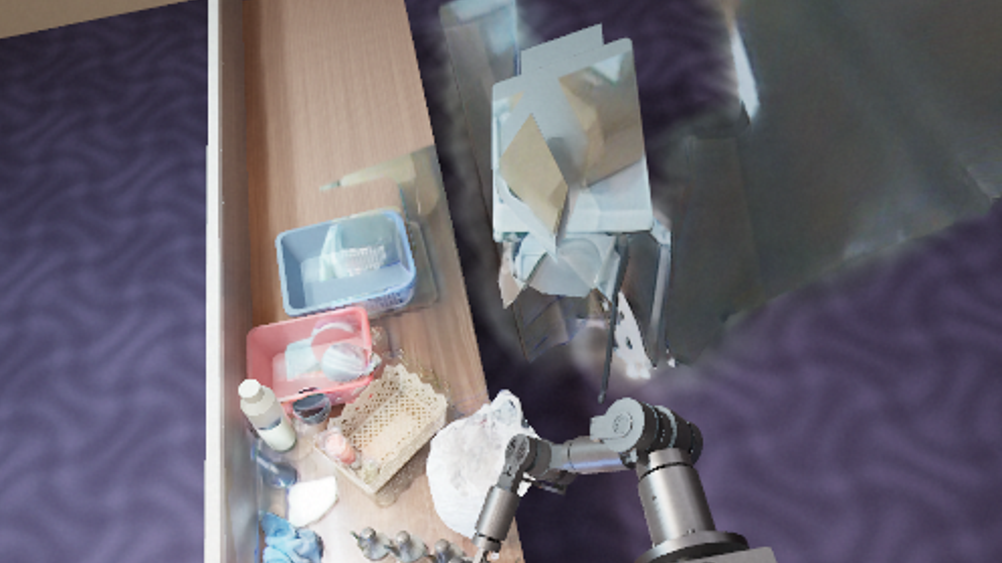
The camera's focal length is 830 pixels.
longest extent of the beige rectangular basket at column 407, row 402 (m) ... 0.3
viewer distance to the beige rectangular basket at column 407, row 402 (m) ... 2.1
width of the beige rectangular basket at column 407, row 402 (m) ... 0.2
lens-to-blue cloth at column 295, row 551 distance (m) ... 1.9
